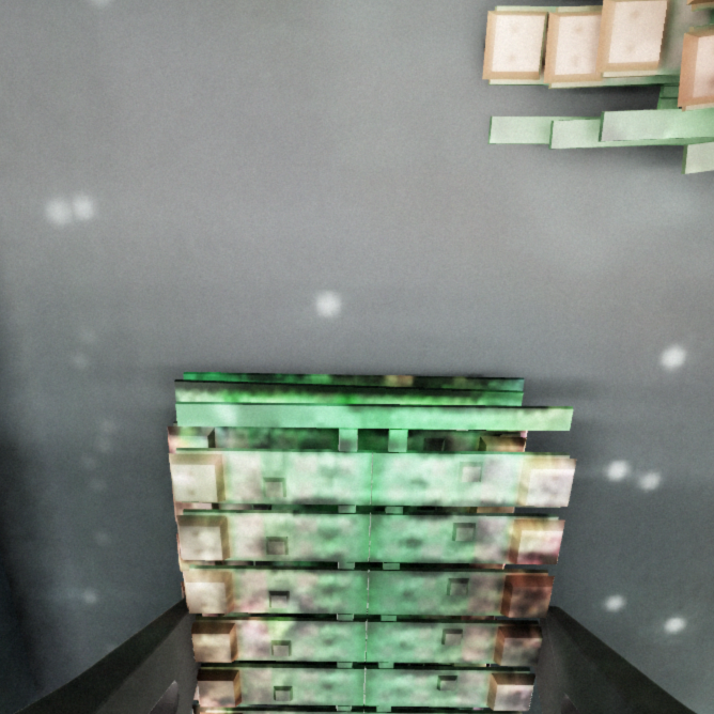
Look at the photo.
I want to know how far the circuit board panel at (x=267, y=530) is from the spot at pixel (x=124, y=49).
Options: 12.9 centimeters | 34.8 centimeters | 7.8 centimeters | 21.2 centimeters
7.8 centimeters
Give me the depth of the circuit board panel at (x=267, y=530).
Options: 9.5 centimeters | 5.6 centimeters
9.5 centimeters
Pick the nearer of the spot at pixel (x=669, y=626) and the spot at pixel (x=124, y=49).
Options: the spot at pixel (x=124, y=49) | the spot at pixel (x=669, y=626)
the spot at pixel (x=124, y=49)
Using depth, how far is the spot at pixel (x=593, y=684) from the spot at pixel (x=373, y=397)?
Options: 10.6 centimeters | 5.4 centimeters
5.4 centimeters
Where along the depth axis is the spot at pixel (x=593, y=684), counting from the camera?
Options: 3.7 centimeters | 8.0 centimeters | 1.7 centimeters | 0.8 centimeters
8.0 centimeters
The spot at pixel (x=408, y=527): less than 6 centimeters from camera?
Options: No | Yes
No
